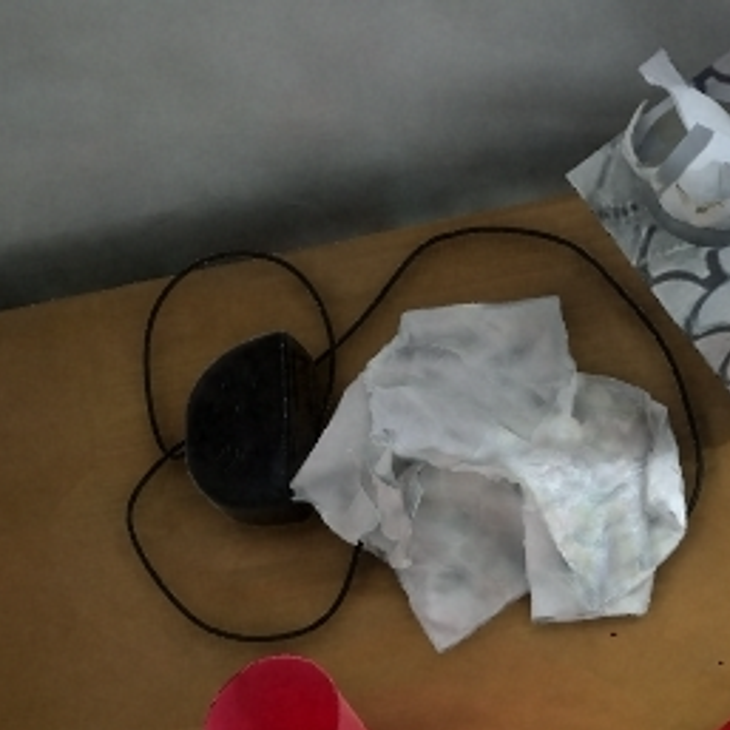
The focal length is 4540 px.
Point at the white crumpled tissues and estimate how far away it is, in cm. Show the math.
Position in the image: (532, 453)
Opposite edges: (379, 352), (636, 616)
Apparent size = sqrt((636 - 379)**2 + (616 - 352)**2) = 368 px
Actual size ~ 19.7 cm
Depth = focal length * actual size / apparent size = 4540 * 19.7 / 368 = 243.0 cm
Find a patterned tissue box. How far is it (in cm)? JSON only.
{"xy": [691, 203], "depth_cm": 218.6}
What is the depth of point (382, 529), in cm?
232.9
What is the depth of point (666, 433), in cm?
233.7
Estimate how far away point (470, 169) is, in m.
2.502
